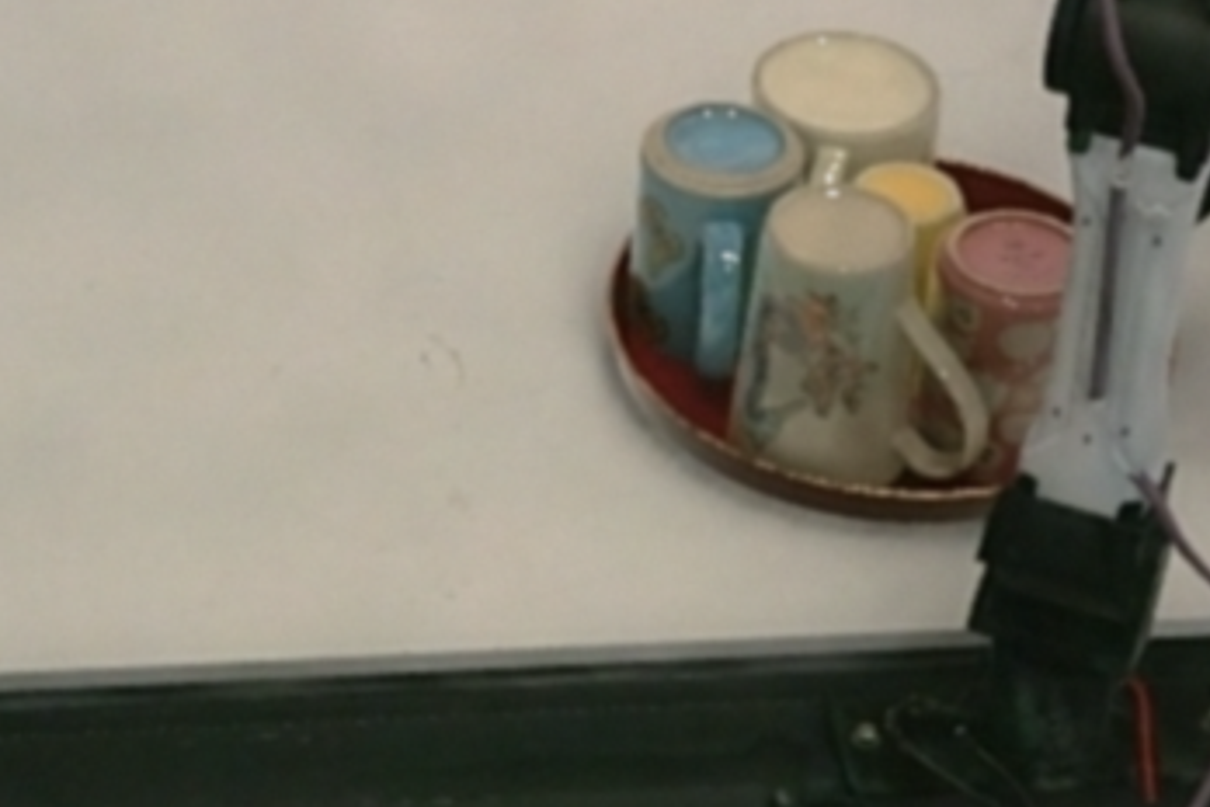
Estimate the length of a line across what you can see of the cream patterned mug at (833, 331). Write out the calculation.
Physical size ≈ 10.4 cm
Endpoints: (748, 316), (952, 352)
Size in the image = √((952 − 748)² + (352 − 316)²) = 207 px
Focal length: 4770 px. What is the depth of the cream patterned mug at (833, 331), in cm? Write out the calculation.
Depth = focal length × physical size ÷ size in the image = 4770 × 10.4 ÷ 207 = 239.7 cm
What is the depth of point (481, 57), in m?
2.75
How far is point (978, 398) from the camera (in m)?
2.40
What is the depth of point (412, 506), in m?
2.40
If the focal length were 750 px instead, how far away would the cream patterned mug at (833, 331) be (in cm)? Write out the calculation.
Depth = focal length × physical size ÷ size in the image = 750 × 10.4 ÷ 207 = 37.7 cm
